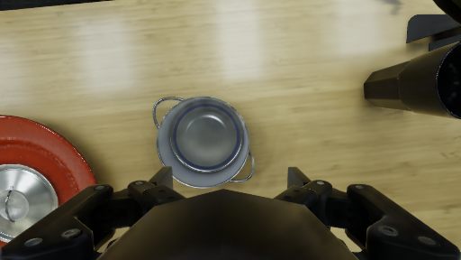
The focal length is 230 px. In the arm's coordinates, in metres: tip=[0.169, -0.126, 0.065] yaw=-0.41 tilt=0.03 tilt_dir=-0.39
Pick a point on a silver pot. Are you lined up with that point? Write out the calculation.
Silver pot: at (204, 154)
Where the gripper would land: (227, 141)
Error right in the picture ≈ -0.034 m
Error up in the picture ≈ -0.020 m
Picture right, in the arm's axes = (cos(yaw), sin(yaw)) = (cos(-0.41), sin(-0.41)) = (0.917, -0.399)
Picture up, in the arm's axes = (-sin(yaw), cos(yaw)) = (0.399, 0.917)
Move = error right × picture right + error up × picture up = -0.034 × (0.917, -0.399) + (-0.020) × (0.399, 0.917) = (-0.039, -0.005) m
Goal = tip + move = (0.169, -0.126) + (-0.039, -0.005) = (0.130, -0.131) m
Length of the move = √((-0.039)² + (-0.005)²) = 0.039 m
Lined up (within 0.02 m)? 0.039 ≥ 0.02, so no
